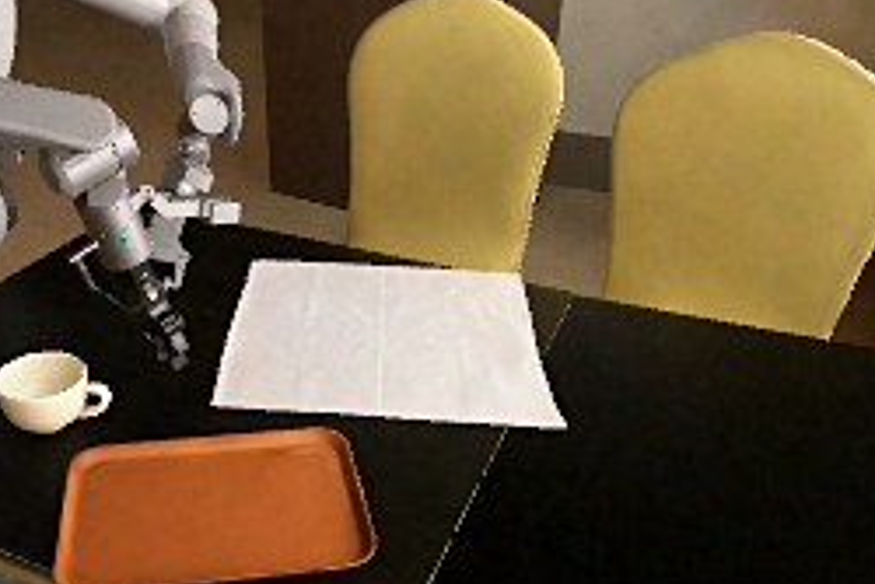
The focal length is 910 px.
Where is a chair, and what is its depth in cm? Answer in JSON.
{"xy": [428, 176], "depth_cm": 191.9}
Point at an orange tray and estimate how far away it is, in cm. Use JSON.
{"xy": [190, 512], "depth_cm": 94.3}
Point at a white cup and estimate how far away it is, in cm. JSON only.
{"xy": [29, 379], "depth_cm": 109.2}
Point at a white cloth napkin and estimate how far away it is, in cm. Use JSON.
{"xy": [341, 309], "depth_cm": 132.6}
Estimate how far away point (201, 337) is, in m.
1.258
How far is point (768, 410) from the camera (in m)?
1.110
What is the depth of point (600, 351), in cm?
123.8
